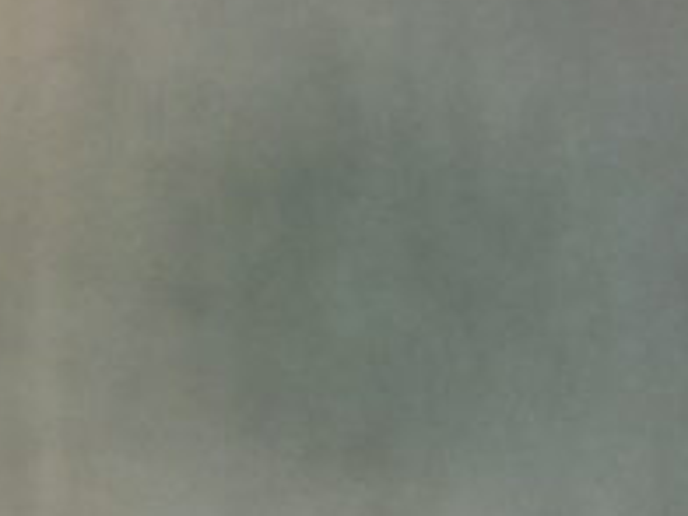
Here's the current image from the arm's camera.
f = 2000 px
Please give distance of pixel column 142, row 458 from pixel column 468, row 19. Give it in centimetres.

About 7.7 cm.

What distance separates pixel column 142, row 458 from the camera? Give it in centimetres.

About 27.3 cm.

Compute the norm of the vector from pixel column 549, row 128 to pixel column 503, row 363. Give it in centimetres.

About 3.2 cm.

Work out how far pixel column 15, row 1 is from the camera's viewpoint. Give it in centimetres.

About 25.4 cm.

